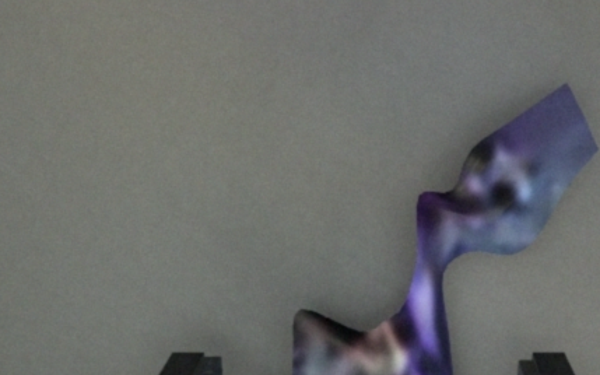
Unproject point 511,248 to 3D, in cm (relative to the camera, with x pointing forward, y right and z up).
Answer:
(17.0, 5.0, -1.5)

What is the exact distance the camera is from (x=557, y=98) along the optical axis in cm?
17.2

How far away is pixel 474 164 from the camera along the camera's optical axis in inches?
6.68

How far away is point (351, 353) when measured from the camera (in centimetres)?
16.1

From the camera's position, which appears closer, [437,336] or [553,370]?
[553,370]

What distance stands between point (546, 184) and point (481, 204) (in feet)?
0.054

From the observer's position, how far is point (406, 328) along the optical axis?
0.163 m

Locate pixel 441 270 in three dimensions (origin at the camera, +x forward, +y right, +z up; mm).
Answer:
(171, 34, -20)

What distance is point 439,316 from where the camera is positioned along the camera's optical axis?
0.168 metres

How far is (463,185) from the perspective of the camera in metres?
0.170

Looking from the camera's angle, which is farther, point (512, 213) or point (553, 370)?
point (512, 213)

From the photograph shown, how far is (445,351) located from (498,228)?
32mm

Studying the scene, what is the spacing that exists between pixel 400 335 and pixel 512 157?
50 mm

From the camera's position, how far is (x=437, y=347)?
0.543 feet

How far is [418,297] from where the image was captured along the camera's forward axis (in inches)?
6.55

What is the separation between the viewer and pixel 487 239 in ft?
0.558

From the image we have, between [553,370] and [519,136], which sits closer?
[553,370]

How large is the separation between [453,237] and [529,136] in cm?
3.0

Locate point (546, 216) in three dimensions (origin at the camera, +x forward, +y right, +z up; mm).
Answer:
(170, 59, -7)

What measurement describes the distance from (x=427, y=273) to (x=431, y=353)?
18mm
